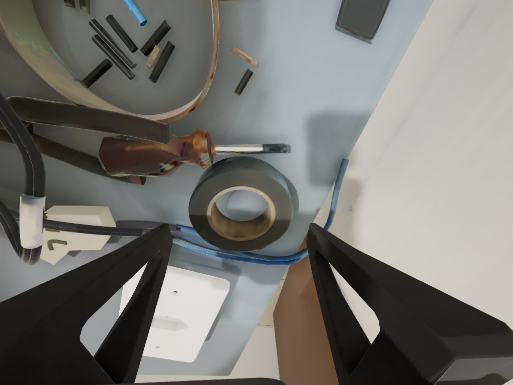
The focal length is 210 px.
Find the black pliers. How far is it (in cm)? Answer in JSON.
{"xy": [65, 112], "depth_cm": 9.2}
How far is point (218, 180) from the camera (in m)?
0.115
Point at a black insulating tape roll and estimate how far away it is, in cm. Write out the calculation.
Position in the image: (219, 229)
Endpoints: (196, 184), (289, 225)
Span in pixels = sqrt((289 - 196)^2 + (225 - 184)^2) = 102 px
True span ≈ 6.3 cm
Depth = focal length * true span / span in pixels = 210 * 6.3 / 102 = 13.0 cm
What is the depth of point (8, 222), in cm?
8.7
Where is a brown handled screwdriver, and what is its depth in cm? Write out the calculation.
Position in the image: (129, 159)
Endpoints: (98, 159), (286, 143)
Span in pixels = sqrt((286 - 98)^2 + (159 - 143)^2) = 189 px
True span ≈ 9.5 cm
Depth = focal length * true span / span in pixels = 210 * 9.5 / 189 = 10.6 cm
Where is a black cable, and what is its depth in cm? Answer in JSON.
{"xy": [32, 213], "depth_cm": 6.7}
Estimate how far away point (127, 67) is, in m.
0.100
